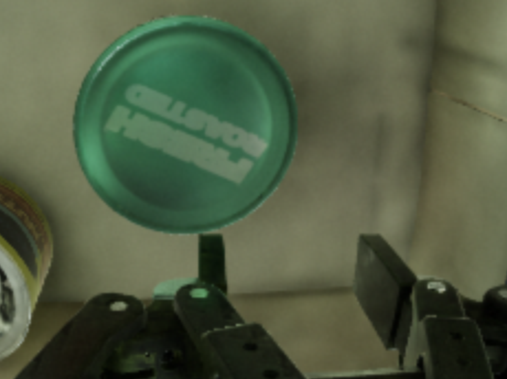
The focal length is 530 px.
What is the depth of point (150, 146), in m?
0.200
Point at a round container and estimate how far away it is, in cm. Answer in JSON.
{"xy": [16, 247], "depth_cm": 23.3}
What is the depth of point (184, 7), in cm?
24.3
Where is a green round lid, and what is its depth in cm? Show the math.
Location: (146, 135)
Edges: (73, 124), (297, 124)
Size in pixels = 297 - 73 = 224 px
True size: about 8.6 cm
Distance = focal length * true size / size in pixels = 530 * 8.6 / 224 = 20.3 cm
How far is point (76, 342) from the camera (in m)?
0.099
